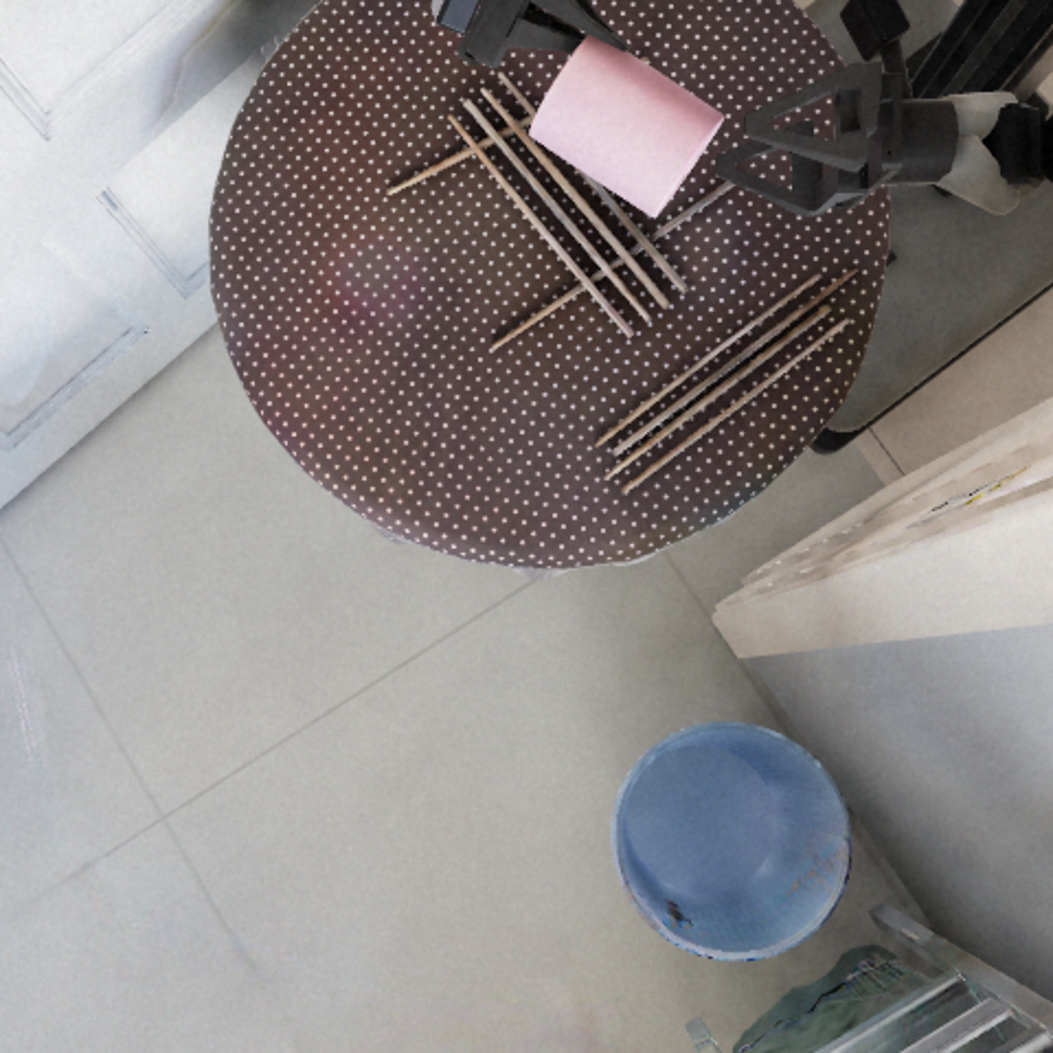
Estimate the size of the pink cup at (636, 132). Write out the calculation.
Actual size ≈ 11.0 cm
Opposite edges: (557, 79), (691, 168)
Size in pixels = sqrt((691 - 557)^2 + (168 - 79)^2) = 161 px
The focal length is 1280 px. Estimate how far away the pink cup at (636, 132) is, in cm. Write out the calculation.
Depth = focal length * actual size / size in pixels = 1280 * 11.0 / 161 = 87.5 cm
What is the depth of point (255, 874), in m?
1.803
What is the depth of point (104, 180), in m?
1.371
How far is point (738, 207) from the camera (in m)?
1.106
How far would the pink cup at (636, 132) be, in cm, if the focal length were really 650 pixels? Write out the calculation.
Depth = focal length * actual size / size in pixels = 650 * 11.0 / 161 = 44.4 cm
